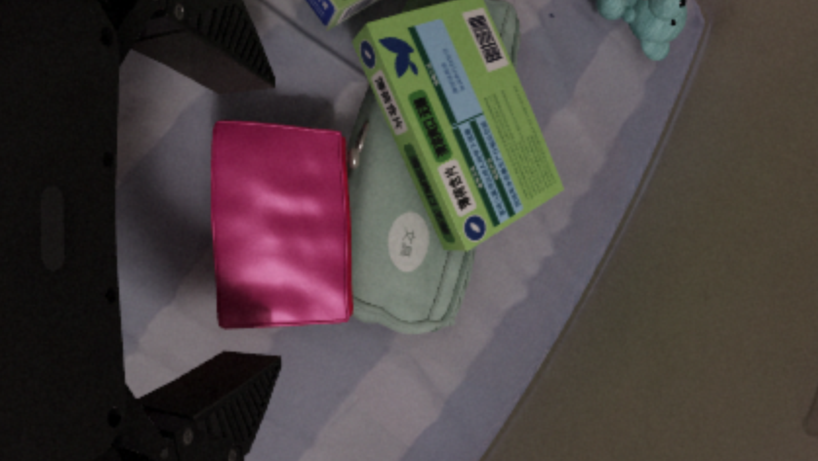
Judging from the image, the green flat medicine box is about 0.122 meters long.
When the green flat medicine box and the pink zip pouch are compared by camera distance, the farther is the green flat medicine box.
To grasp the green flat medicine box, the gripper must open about 0.078 meters.
